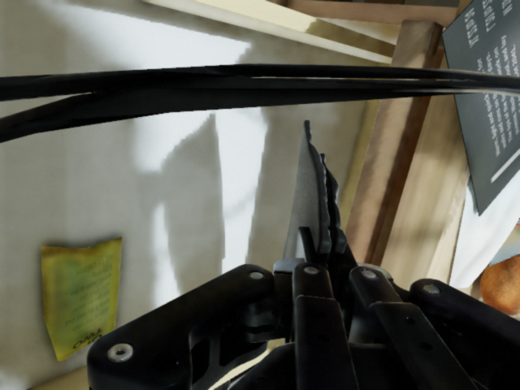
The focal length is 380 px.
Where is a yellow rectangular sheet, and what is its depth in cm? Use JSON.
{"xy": [92, 313], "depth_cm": 31.6}
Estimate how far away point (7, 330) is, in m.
0.282
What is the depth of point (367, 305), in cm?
10.8
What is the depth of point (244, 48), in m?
0.339
